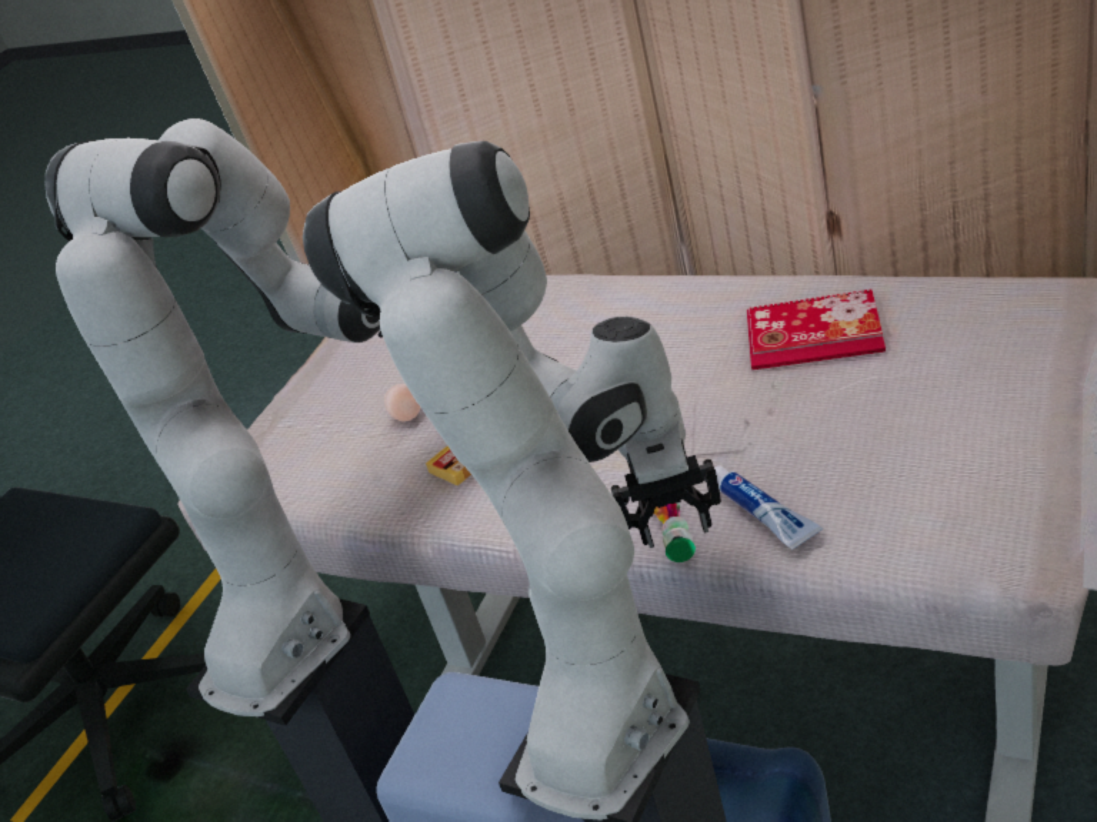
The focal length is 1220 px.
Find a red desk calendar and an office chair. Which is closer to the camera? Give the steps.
Red desk calendar: at (843, 324), depth ≈ 196.8 cm
Office chair: at (40, 567), depth ≈ 249.4 cm
Comparison: 196.8 < 249.4
Closer: red desk calendar
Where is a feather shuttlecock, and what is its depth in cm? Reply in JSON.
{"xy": [672, 527], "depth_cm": 166.6}
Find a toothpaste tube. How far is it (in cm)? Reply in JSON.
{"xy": [736, 487], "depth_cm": 168.8}
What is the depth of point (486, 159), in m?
1.079
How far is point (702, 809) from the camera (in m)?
1.558
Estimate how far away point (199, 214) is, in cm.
133.5
